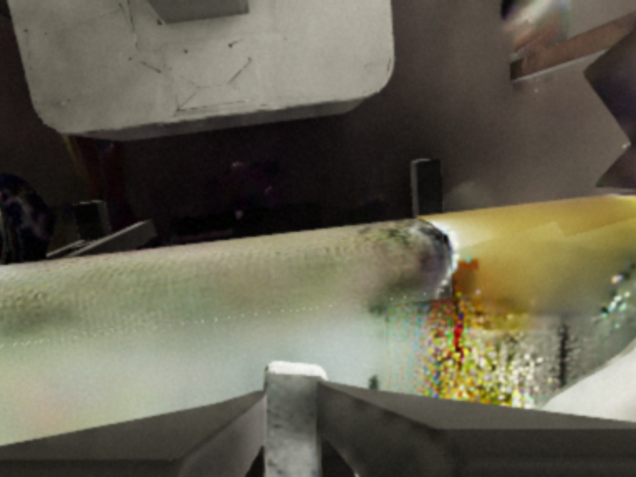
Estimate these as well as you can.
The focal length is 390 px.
What's the 3D distance point x=547, y=58 to point x=615, y=363?
A. 78 centimetres
B. 44 centimetres
C. 24 centimetres
D. 14 centimetres

A.

I want to know how far point x=101, y=35 is from point x=592, y=373.
A. 61 centimetres
B. 110 centimetres
C. 199 centimetres

A.

Compute the depth of point x=615, y=363 in camera coordinates.
A. 9 centimetres
B. 4 centimetres

A.

Tell me how far it is between point x=250, y=72 and point x=183, y=70.
A. 4 centimetres
B. 9 centimetres
C. 2 centimetres
D. 19 centimetres

B.

how far past point x=592, y=373 is point x=183, y=70, depth-wise
A. 42 centimetres
B. 65 centimetres

A.

